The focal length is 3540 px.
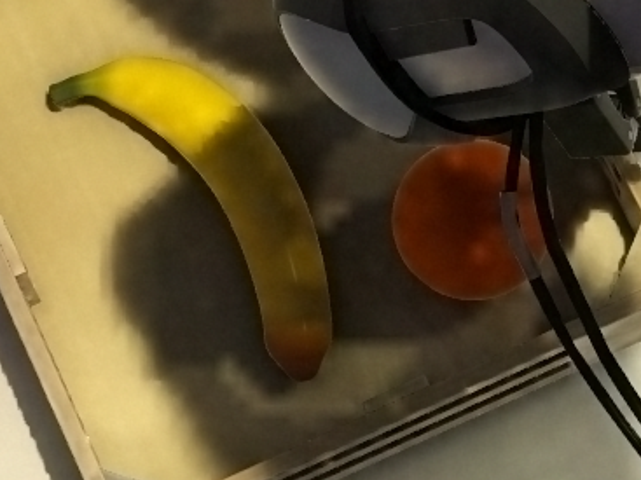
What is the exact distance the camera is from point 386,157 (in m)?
1.627

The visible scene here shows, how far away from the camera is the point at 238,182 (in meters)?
1.592

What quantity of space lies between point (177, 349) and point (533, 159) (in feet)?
1.409

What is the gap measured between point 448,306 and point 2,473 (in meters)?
0.215

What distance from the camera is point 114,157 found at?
5.370 feet

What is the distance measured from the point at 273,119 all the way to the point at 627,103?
0.723 feet

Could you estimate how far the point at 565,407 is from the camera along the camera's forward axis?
159.1 cm

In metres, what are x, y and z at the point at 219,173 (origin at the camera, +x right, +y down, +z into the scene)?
(-0.046, -0.030, 1.598)

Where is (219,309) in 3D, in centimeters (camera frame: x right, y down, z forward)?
(-4.6, 3.2, 161.1)

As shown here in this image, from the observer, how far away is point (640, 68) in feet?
3.539

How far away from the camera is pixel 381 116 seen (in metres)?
1.242

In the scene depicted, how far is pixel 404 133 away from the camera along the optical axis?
125.2 cm

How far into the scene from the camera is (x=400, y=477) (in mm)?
1586

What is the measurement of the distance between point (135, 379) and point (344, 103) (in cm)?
37.8

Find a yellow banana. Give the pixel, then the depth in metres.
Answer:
(261,212), 1.586 metres
